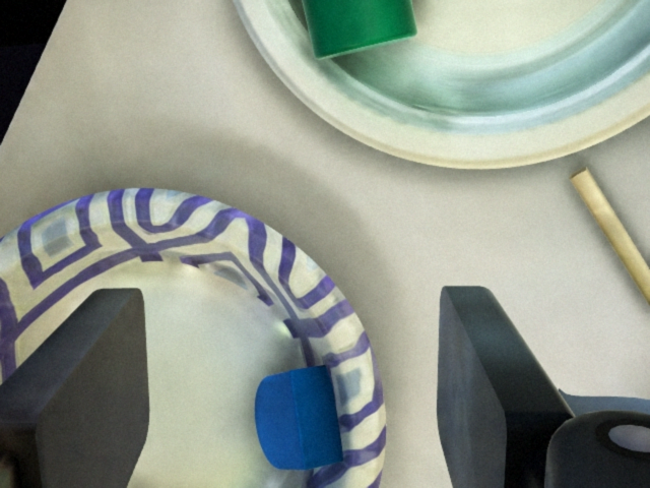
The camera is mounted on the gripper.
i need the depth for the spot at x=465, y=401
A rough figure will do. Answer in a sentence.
The camera sees the spot at x=465, y=401 at a depth of 0.08 m.

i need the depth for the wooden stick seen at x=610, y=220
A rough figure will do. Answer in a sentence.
The camera sees the wooden stick seen at x=610, y=220 at a depth of 0.22 m.

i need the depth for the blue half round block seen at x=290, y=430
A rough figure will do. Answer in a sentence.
The camera sees the blue half round block seen at x=290, y=430 at a depth of 0.23 m.

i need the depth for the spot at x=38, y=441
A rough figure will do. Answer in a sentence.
The camera sees the spot at x=38, y=441 at a depth of 0.06 m.

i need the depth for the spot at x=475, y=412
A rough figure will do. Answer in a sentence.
The camera sees the spot at x=475, y=412 at a depth of 0.07 m.

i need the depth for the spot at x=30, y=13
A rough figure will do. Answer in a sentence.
The camera sees the spot at x=30, y=13 at a depth of 0.43 m.

